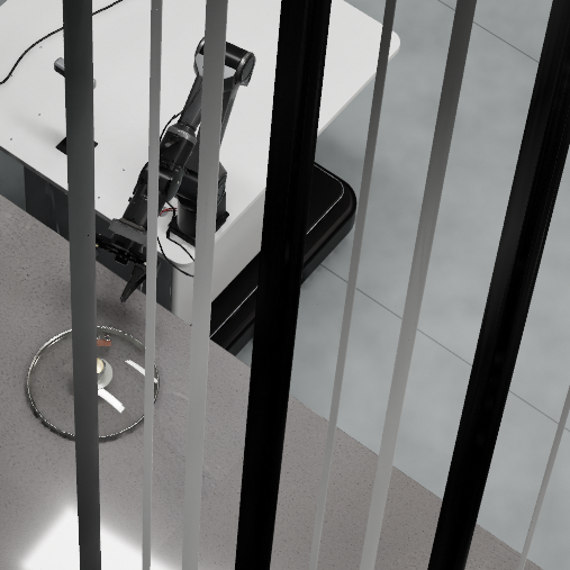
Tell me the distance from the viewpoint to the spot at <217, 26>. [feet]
8.5
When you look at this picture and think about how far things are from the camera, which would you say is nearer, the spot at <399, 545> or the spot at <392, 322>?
spot at <399, 545>
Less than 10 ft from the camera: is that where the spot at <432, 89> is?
no
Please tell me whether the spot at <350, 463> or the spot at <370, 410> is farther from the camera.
spot at <370, 410>
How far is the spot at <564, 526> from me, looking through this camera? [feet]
17.7
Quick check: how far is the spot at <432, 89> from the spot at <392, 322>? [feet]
2.2
